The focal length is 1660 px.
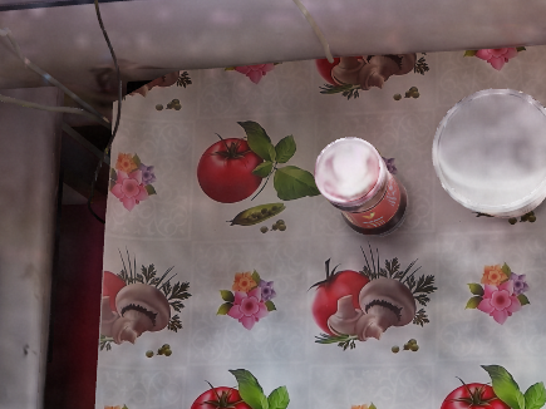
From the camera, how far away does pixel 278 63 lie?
1713 millimetres

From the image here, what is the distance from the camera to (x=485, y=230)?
161.9cm

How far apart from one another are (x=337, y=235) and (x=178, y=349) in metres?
0.196

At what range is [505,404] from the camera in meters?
1.568

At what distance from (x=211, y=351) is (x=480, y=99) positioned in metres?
0.369

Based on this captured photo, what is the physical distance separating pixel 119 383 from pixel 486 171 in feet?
1.405

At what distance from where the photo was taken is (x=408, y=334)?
1610mm

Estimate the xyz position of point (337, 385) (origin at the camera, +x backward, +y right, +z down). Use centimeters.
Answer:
(-161.6, 6.3, 17.7)

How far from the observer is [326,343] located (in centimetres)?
163.0

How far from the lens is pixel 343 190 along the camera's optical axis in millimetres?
1524

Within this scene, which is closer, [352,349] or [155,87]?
[352,349]

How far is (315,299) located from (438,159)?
0.198 metres

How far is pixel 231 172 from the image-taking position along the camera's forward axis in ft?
5.591

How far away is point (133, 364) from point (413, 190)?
1.088 ft

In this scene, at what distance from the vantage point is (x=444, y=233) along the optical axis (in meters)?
1.629

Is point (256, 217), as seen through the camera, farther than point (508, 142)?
Yes

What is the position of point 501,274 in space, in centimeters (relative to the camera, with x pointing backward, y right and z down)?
(-160.3, 22.2, 6.8)

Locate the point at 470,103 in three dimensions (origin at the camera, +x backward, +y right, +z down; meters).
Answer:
(-1.564, 0.187, -0.096)

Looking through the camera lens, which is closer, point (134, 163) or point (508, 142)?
point (508, 142)

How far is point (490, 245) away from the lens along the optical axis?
1.614 meters

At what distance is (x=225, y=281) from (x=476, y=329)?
10.26 inches
